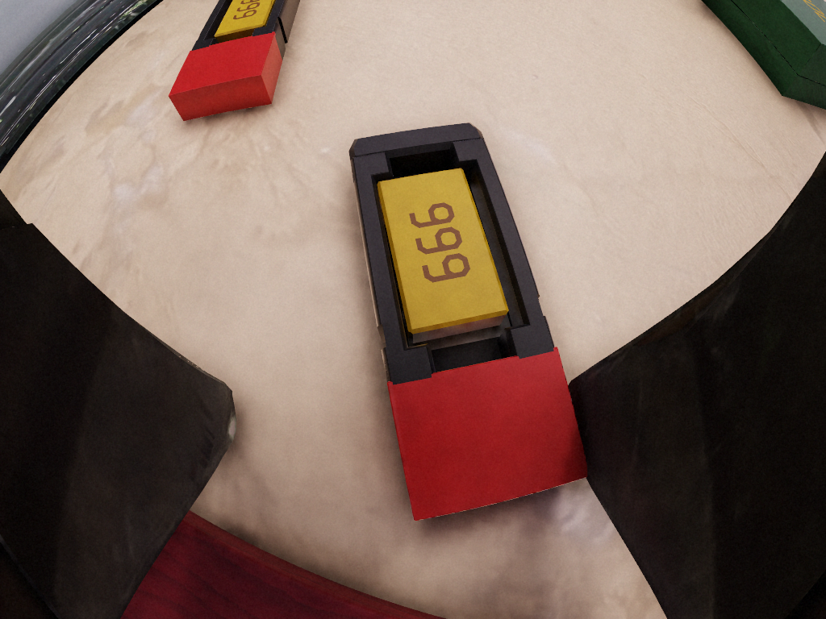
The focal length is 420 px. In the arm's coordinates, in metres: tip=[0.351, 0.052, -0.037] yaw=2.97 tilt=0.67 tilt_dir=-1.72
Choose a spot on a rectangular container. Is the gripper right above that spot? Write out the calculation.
Rectangular container: pixel (204, 82)
Spot straight below the gripper: (407, 378)
Error right in the image ≈ -0.070 m
Error up in the image ≈ 0.095 m
Image right, in the arm's axes = (cos(yaw), sin(yaw)) = (cos(2.97), sin(2.97)) = (-0.985, 0.171)
Image up, in the arm's axes = (-sin(yaw), cos(yaw)) = (-0.171, -0.985)
Move = error right × image right + error up × image up = -0.070 × (-0.985, 0.171) + 0.095 × (-0.171, -0.985) = (0.053, -0.106) m
New position = tip + move = (0.351, 0.052) + (0.053, -0.106) = (0.404, -0.054) m
Length of the move = √(0.053² + (-0.106)²) = 0.119 m
Lined up (within 0.02 m)? 0.119 ≥ 0.02, so no
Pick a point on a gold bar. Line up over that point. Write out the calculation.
Gold bar: pixel (443, 227)
Spot straight below the gripper: (407, 378)
Error right in the image ≈ 0.008 m
Error up in the image ≈ 0.033 m
Image right, in the arm's axes = (cos(yaw), sin(yaw)) = (cos(2.97), sin(2.97)) = (-0.985, 0.171)
Image up, in the arm's axes = (-sin(yaw), cos(yaw)) = (-0.171, -0.985)
Move = error right × image right + error up × image up = 0.008 × (-0.985, 0.171) + 0.033 × (-0.171, -0.985) = (-0.014, -0.031) m
New position = tip + move = (0.351, 0.052) + (-0.014, -0.031) = (0.337, 0.021) m
Length of the move = √((-0.014)² + (-0.031)²) = 0.034 m
Lined up before the move (within 0.02 m)? 0.034 ≥ 0.02, so no
